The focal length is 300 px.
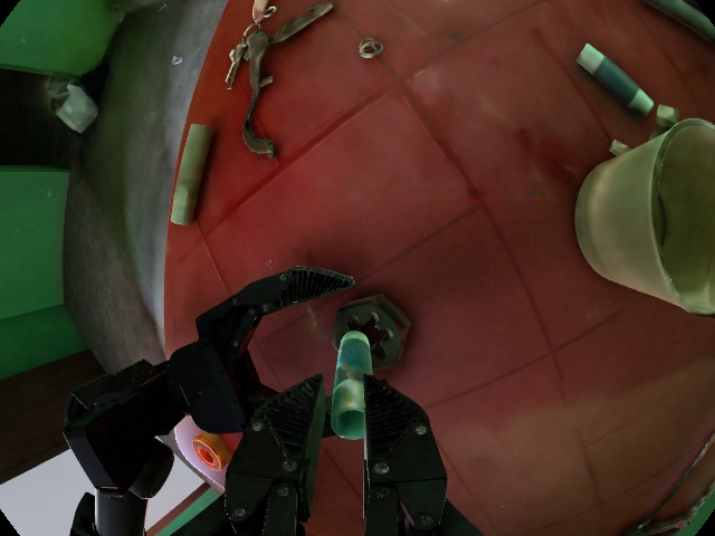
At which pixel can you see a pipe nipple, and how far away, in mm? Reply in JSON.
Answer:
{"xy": [345, 413], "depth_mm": 133}

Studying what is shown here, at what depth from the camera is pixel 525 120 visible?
0.175 metres

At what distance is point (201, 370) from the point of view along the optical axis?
186mm

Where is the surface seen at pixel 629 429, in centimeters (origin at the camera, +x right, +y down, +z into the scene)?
(25.8, 15.3, 16.6)

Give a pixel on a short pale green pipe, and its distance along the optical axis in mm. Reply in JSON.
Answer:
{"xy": [197, 160], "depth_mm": 257}

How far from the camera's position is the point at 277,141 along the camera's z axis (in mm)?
243

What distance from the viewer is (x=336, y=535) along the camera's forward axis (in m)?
0.300

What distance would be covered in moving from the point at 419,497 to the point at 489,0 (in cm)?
32.2

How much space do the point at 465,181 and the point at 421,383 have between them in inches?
6.42

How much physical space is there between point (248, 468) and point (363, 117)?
234 mm

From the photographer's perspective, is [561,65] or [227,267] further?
[227,267]

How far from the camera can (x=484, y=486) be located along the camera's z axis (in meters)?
0.222

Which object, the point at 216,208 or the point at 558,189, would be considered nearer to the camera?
the point at 558,189

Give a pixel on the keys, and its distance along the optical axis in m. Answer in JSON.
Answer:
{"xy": [256, 40], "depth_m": 0.215}

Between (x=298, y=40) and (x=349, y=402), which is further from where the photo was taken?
(x=298, y=40)

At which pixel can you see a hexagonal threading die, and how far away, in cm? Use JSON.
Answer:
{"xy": [392, 324], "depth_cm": 20.8}

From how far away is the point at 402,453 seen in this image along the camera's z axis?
0.274 ft

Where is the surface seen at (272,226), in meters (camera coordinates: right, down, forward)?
(-0.076, -0.037, 0.256)

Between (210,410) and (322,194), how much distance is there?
192mm

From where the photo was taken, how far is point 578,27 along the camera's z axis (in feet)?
0.459

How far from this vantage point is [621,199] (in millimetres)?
107
